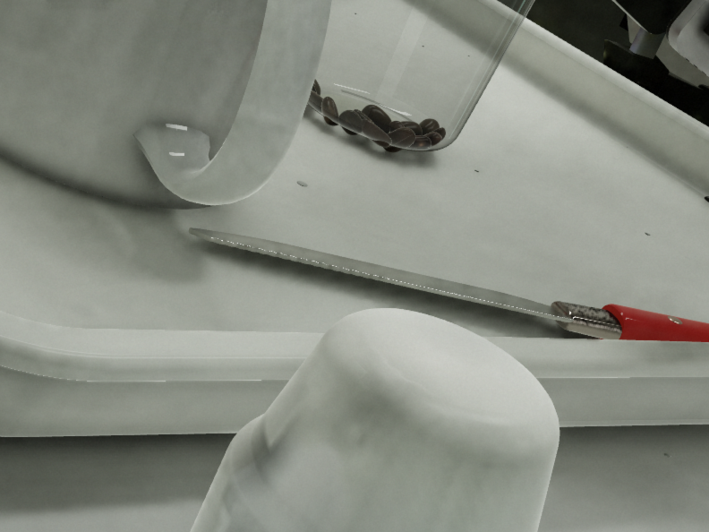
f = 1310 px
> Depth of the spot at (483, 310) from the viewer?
356 mm
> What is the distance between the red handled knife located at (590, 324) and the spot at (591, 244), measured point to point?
100 mm
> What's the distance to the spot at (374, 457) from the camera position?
135 mm
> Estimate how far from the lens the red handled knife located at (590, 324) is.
359 mm
